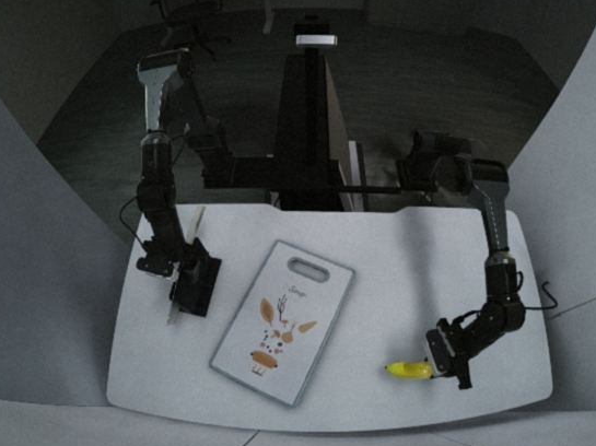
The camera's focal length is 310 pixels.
How broad is the white cutting board at (x=277, y=356), in centimetres? Answer: 22.4 cm
how far the yellow banana at (x=395, y=367) from the white cutting board at (x=277, y=356)
I need it in centimetres. Answer: 26.2 cm
